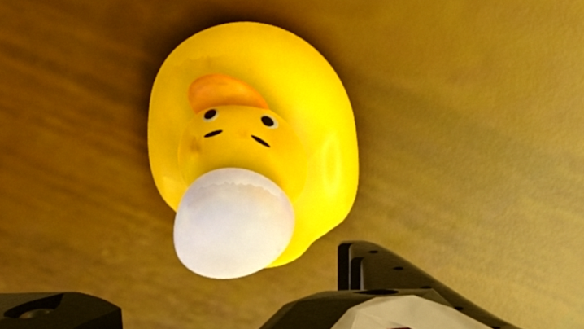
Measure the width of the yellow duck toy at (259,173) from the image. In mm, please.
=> 49 mm
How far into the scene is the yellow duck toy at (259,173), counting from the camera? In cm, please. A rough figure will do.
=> 19 cm
